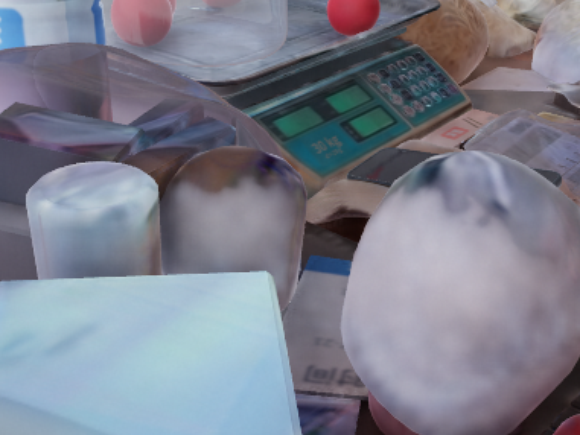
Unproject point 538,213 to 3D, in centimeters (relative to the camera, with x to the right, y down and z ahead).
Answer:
(8.9, -0.1, 30.6)

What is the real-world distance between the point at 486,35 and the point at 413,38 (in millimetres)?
119

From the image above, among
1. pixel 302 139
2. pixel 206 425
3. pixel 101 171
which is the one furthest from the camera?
pixel 302 139

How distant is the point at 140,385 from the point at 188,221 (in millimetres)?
145

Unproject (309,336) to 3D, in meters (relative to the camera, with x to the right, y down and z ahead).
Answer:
(0.010, 0.061, 0.428)

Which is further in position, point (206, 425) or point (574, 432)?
point (574, 432)

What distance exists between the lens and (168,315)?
0.312m

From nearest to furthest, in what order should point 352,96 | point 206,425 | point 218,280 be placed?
point 206,425, point 218,280, point 352,96

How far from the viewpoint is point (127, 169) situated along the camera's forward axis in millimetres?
392

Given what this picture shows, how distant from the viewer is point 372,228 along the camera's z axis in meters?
0.337

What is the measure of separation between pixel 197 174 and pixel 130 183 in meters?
0.047

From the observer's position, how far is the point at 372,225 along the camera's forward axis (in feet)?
1.112

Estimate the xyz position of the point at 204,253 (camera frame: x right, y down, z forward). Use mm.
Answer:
(-41, 17, 407)

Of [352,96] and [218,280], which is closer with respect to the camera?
[218,280]

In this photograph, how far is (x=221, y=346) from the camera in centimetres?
29.6

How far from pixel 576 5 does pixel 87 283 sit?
960 millimetres

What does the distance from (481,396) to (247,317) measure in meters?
0.090

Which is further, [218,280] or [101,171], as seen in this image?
[101,171]

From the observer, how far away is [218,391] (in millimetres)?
274

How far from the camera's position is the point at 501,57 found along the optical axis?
117.8 cm

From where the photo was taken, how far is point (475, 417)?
1.043 feet

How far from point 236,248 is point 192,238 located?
0.073 ft

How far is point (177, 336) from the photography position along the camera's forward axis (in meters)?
0.300
